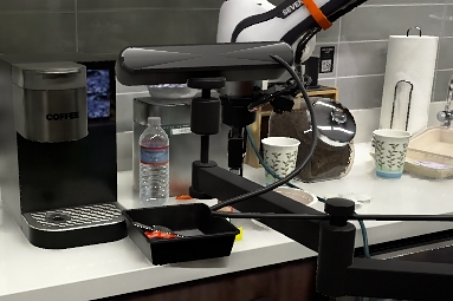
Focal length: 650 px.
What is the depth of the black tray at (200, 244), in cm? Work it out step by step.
True size ≈ 20.2 cm
Opposite edges: (130, 238), (237, 227)
Apparent size = √((237 - 130)² + (238 - 227)²) = 108 px
Distance from the camera = focal length × true size / apparent size = 650 × 20.2 / 108 = 121.6 cm
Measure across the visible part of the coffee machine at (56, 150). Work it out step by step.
True size ≈ 31.5 cm
Opposite edges: (53, 53), (59, 208)
Apparent size = √((59 - 53)² + (208 - 53)²) = 155 px
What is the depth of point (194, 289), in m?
1.182
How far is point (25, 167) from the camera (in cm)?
126.1
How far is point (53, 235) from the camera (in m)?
1.193
